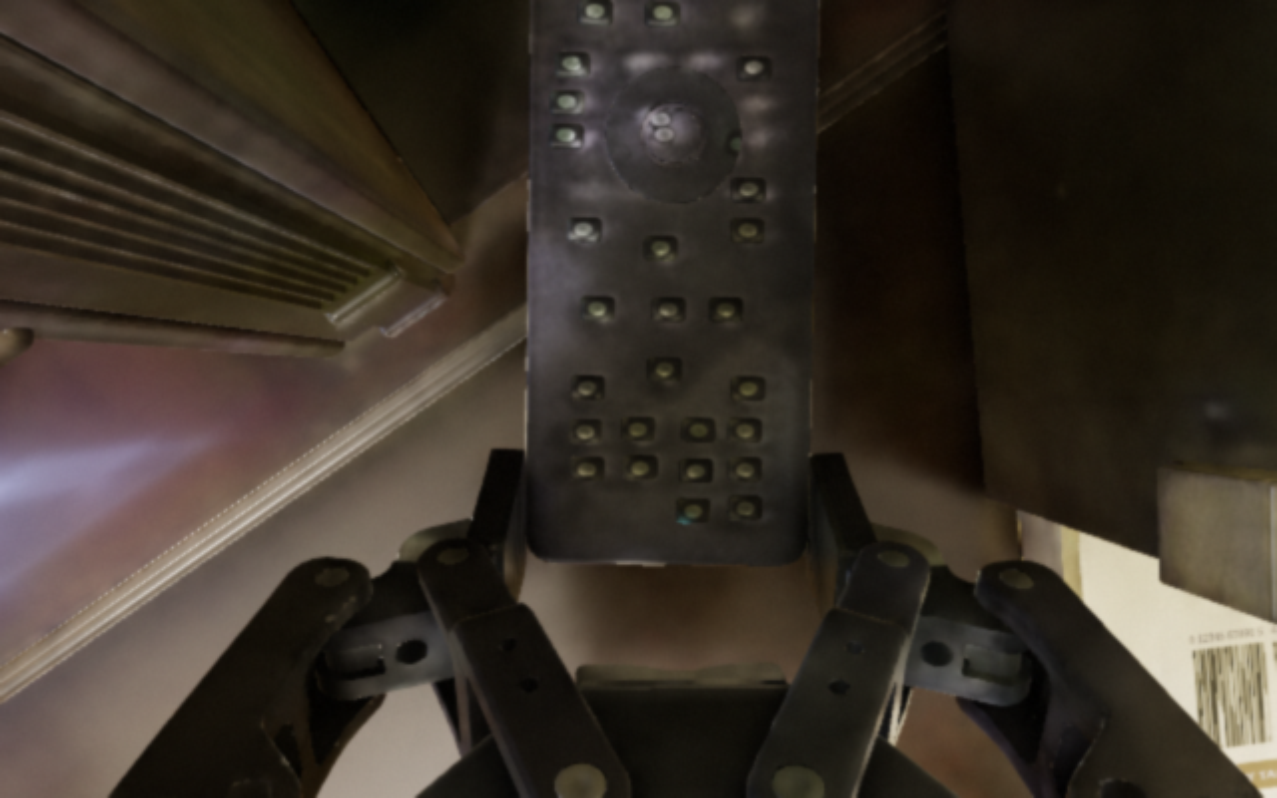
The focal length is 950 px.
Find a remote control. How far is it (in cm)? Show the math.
Location: (671, 234)
Edge pixels: (527, 280), (814, 283)
Size in pixels = √((814 - 527)² + (283 - 280)²) = 287 px
Physical size ≈ 5.7 cm
Distance from the camera = focal length × physical size / size in pixels = 950 × 5.7 / 287 = 18.9 cm
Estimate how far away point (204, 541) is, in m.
0.247
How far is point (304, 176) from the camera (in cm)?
13.1
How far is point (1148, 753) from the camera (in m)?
0.120
